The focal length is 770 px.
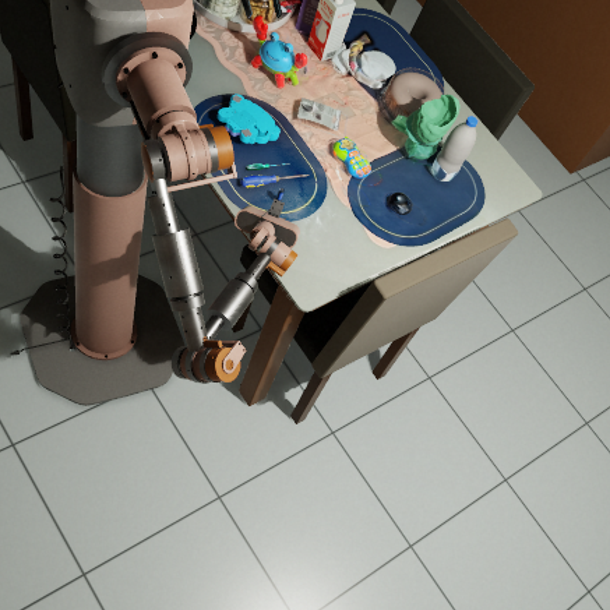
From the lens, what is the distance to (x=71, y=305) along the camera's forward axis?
259.4 centimetres

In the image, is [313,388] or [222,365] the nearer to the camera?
[222,365]

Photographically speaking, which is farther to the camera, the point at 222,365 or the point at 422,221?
the point at 422,221

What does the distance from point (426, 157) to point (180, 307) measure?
1116 mm

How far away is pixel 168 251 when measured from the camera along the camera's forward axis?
4.445ft

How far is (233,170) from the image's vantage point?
4.571 ft

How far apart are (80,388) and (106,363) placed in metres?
0.121

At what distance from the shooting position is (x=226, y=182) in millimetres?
2041

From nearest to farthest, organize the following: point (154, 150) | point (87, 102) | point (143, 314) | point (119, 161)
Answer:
point (154, 150), point (87, 102), point (119, 161), point (143, 314)

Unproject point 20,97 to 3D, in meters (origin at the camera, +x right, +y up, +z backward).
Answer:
(-0.982, 0.715, -2.747)

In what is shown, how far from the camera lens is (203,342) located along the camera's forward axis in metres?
1.406

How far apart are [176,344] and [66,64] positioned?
120.1 centimetres

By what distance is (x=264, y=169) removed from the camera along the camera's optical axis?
209.6cm

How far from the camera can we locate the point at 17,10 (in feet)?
7.482

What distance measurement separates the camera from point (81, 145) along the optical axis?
1785 millimetres

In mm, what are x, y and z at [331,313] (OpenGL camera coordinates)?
(78, -25, -2266)

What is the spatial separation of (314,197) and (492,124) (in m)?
0.738
